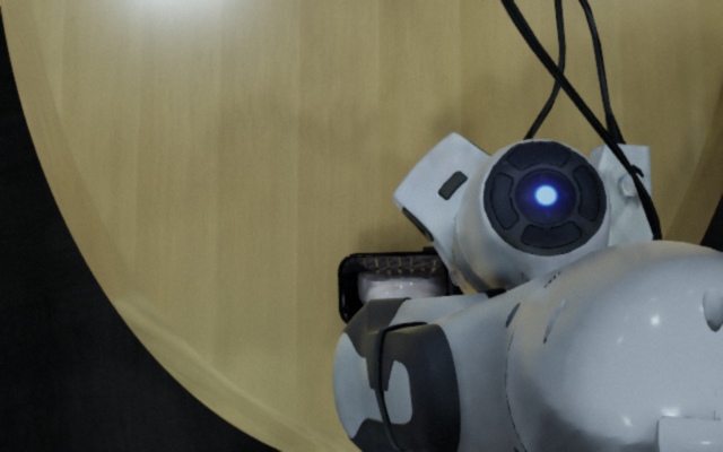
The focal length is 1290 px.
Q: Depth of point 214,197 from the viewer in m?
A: 1.201
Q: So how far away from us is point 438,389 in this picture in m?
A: 0.574
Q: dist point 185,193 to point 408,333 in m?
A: 0.624
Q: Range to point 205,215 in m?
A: 1.198
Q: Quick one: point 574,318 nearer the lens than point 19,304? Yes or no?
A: yes
